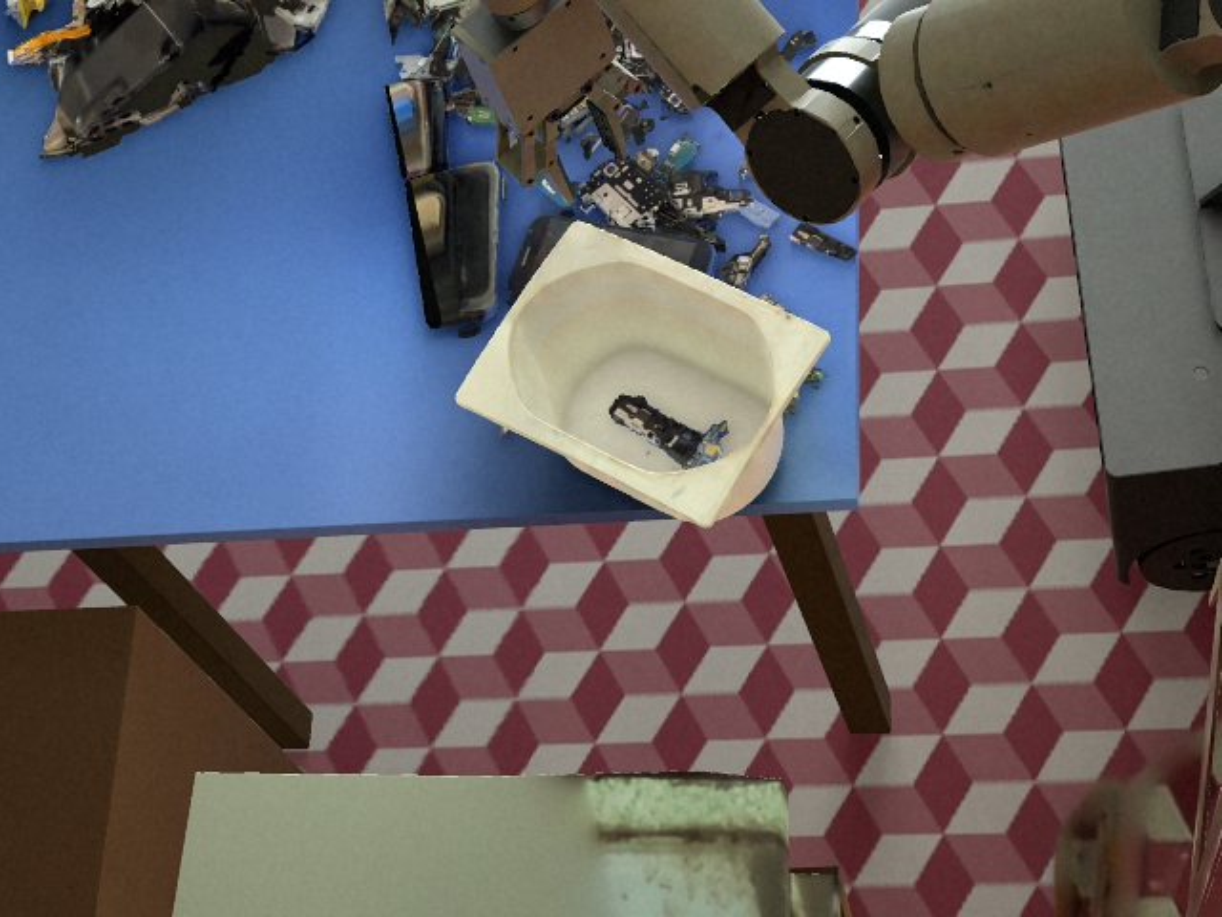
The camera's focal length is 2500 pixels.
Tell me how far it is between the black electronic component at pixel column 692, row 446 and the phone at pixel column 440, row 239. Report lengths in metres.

0.26

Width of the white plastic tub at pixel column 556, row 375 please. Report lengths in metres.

0.20

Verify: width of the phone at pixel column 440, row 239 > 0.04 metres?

Yes

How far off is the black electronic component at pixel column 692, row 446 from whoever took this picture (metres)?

1.70

